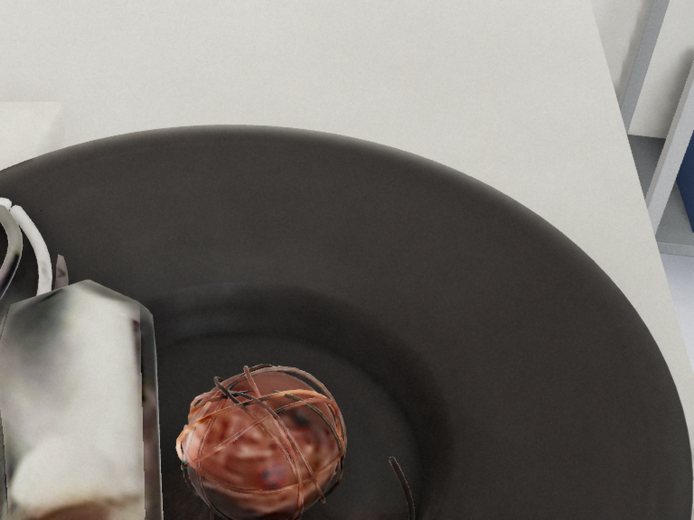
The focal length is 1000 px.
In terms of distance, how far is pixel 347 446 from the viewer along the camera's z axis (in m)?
0.305

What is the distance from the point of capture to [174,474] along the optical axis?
0.954 feet

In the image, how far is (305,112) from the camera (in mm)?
465

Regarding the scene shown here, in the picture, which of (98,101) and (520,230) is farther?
(98,101)

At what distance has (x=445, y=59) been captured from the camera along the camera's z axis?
51.8 centimetres

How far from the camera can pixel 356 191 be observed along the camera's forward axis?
1.142 feet

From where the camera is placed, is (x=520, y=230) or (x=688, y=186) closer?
(x=520, y=230)

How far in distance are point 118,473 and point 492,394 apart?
11.8cm

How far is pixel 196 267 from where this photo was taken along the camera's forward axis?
33.1 cm

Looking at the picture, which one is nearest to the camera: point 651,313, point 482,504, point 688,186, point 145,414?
point 145,414

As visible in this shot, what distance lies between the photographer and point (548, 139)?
1.529ft

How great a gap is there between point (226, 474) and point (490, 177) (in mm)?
237

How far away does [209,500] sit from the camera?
243 millimetres

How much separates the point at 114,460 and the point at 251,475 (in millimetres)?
32

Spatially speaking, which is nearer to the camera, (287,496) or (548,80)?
(287,496)

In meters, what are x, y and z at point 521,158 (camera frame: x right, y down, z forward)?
(0.079, -0.046, 0.452)

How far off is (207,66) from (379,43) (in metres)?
0.094

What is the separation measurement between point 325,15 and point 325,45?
3.4 cm

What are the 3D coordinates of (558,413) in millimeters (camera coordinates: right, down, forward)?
(59, 43, 282)

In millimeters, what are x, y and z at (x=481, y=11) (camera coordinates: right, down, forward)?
(76, -140, 565)

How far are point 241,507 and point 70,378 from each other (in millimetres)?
51

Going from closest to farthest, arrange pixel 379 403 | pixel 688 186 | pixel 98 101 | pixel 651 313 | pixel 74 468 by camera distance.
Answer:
1. pixel 74 468
2. pixel 379 403
3. pixel 651 313
4. pixel 98 101
5. pixel 688 186

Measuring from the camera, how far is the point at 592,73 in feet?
1.707
